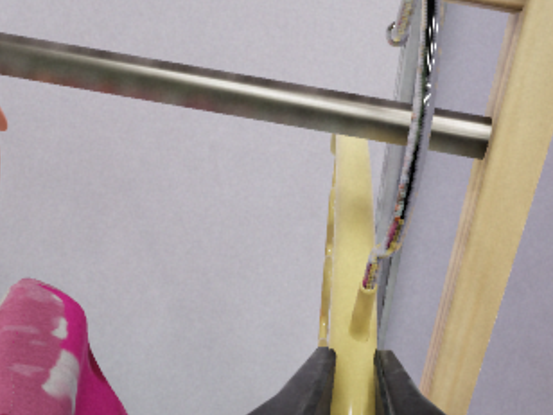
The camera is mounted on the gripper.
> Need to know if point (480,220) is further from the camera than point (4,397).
no
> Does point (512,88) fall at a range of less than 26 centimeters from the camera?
yes
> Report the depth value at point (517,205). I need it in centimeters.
12.5
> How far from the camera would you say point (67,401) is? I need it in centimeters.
29.4
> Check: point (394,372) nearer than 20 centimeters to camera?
yes
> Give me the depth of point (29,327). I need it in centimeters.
30.4
